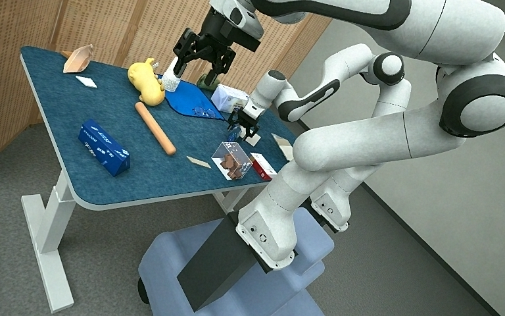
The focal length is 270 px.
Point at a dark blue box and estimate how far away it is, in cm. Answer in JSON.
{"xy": [101, 149], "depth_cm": 68.4}
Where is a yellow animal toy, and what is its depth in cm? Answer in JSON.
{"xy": [150, 94], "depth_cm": 100.1}
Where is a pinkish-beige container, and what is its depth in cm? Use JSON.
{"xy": [79, 56], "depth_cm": 91.2}
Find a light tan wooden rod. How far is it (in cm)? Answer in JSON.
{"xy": [167, 143], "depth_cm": 88.1}
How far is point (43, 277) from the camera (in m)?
1.066
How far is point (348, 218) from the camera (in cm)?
118.0
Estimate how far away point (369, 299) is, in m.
2.230
